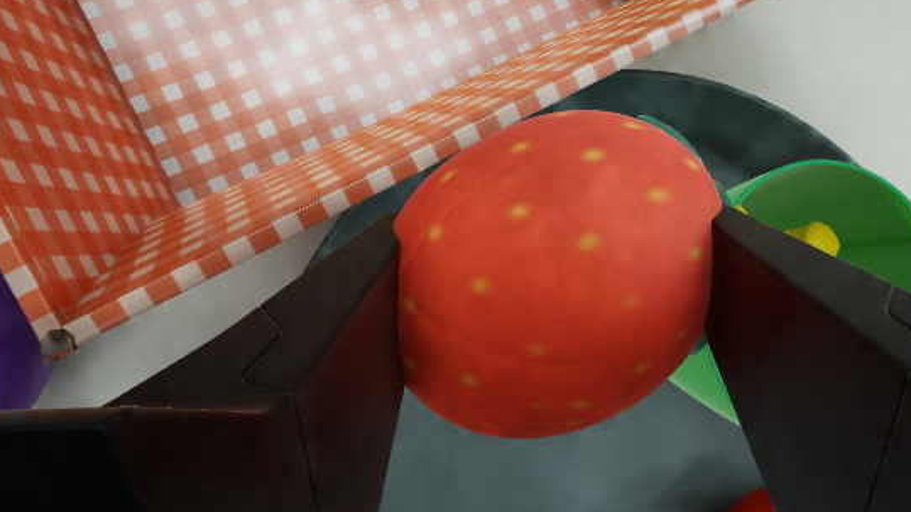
What's the strawberry plush toy at (546, 234)'s width in mm? Answer: About 42 mm
